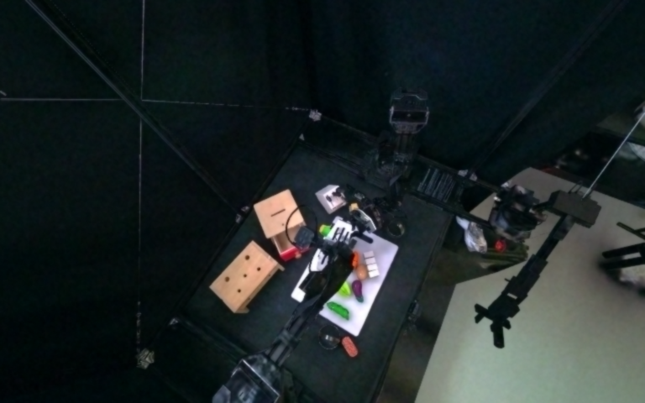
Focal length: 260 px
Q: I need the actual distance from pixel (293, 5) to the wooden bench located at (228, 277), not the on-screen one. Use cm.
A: 92.6 centimeters.
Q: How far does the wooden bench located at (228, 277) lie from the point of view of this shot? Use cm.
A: 93.0 centimeters.
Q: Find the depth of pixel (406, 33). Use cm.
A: 78.0 centimeters.
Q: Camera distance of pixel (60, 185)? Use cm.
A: 48.4 centimeters.
